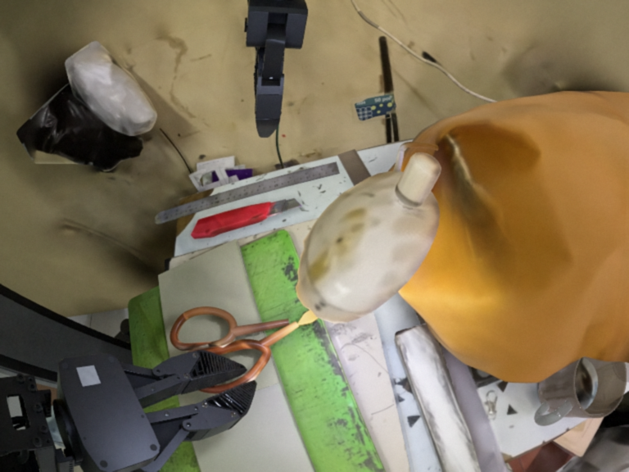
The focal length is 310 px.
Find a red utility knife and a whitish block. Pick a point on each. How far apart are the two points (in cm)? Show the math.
Red utility knife: at (242, 219), depth ≈ 44.0 cm
Whitish block: at (443, 402), depth ≈ 24.6 cm
Gap across the image ≈ 28.6 cm
Depth gap = 44.0 − 24.6 = 19.4 cm
Total distance = √(gap across the image² + depth gap²) = √(28.6² + 19.4²) = 34.6 cm
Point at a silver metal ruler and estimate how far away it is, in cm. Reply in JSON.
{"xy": [186, 207], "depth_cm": 49.6}
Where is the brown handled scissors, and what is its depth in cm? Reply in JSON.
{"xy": [224, 347], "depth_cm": 28.1}
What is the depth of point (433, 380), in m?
0.26
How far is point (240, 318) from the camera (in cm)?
34.6
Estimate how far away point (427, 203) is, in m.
0.10
